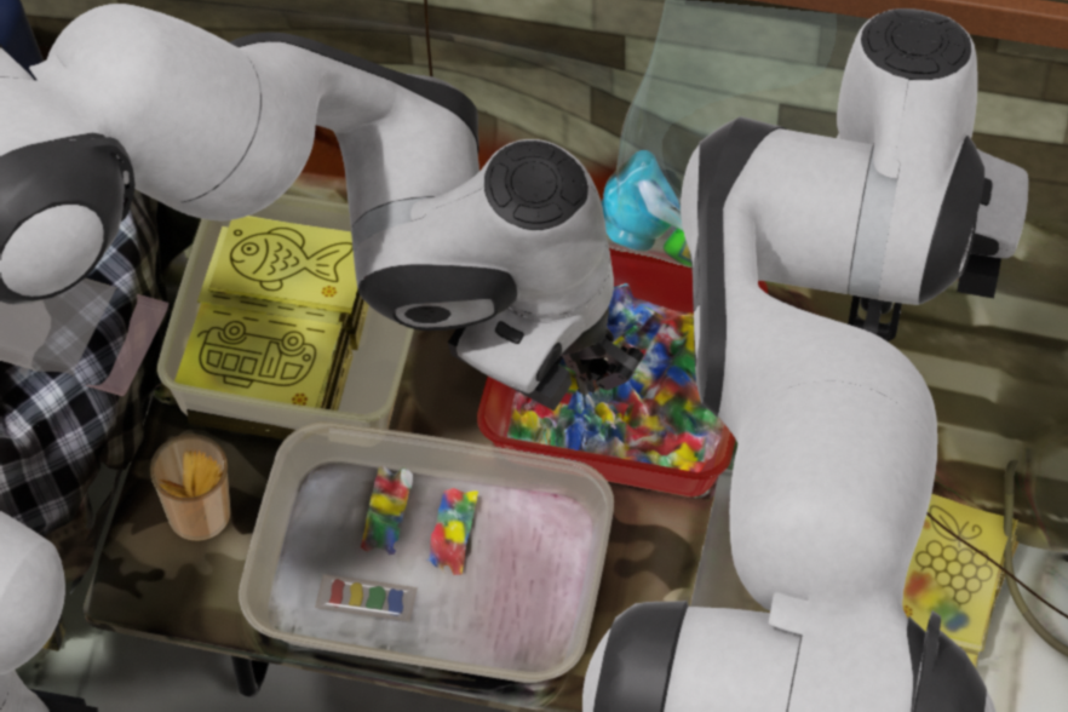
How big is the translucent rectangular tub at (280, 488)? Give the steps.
True size ~ 27.4 cm
Edge pixels: (256, 523), (600, 579)
Size in the image = sqrt((600 - 256)**2 + (579 - 523)**2) = 349 px
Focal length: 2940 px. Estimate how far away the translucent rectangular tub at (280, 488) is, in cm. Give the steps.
Distance from the camera = focal length * true size / size in the image = 2940 * 27.4 / 349 = 230.8 cm
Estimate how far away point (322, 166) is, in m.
2.42
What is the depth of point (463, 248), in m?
2.02
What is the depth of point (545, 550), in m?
2.32
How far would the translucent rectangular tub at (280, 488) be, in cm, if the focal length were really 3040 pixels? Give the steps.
Distance from the camera = focal length * true size / size in the image = 3040 * 27.4 / 349 = 238.7 cm
